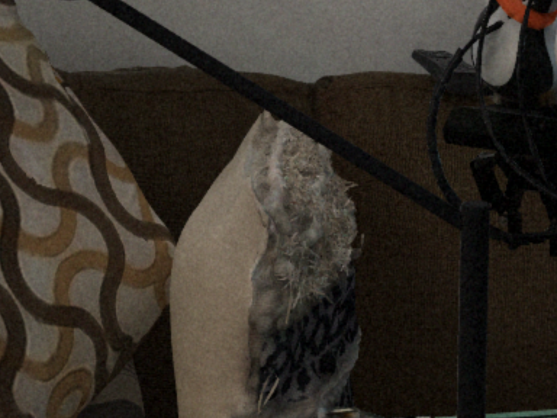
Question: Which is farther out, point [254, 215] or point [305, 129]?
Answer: point [254, 215]

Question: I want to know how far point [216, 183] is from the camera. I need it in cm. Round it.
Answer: 311

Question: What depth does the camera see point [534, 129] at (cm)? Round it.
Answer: 304

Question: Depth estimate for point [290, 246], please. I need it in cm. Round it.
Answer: 291

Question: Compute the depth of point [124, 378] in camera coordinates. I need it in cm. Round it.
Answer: 320

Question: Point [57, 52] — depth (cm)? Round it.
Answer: 365

